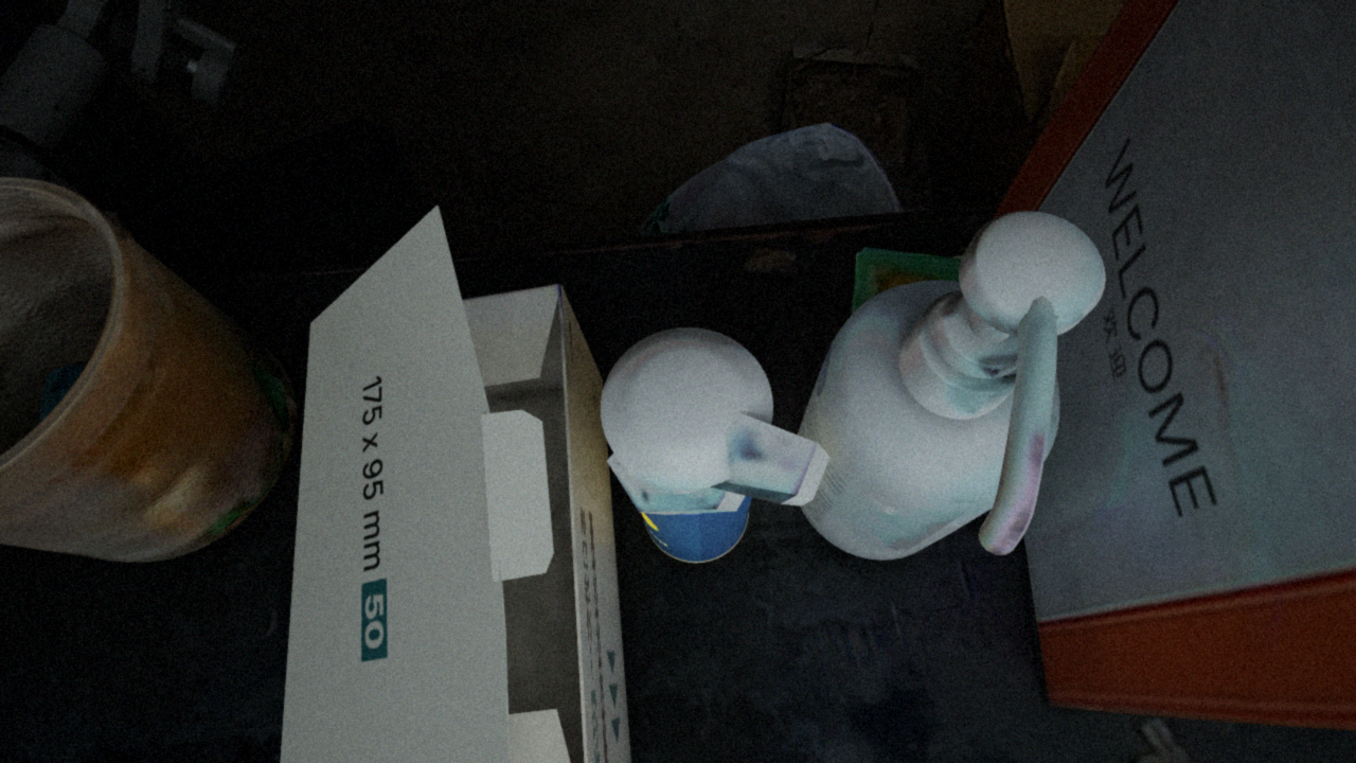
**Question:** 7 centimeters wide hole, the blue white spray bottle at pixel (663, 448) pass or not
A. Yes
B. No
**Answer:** A

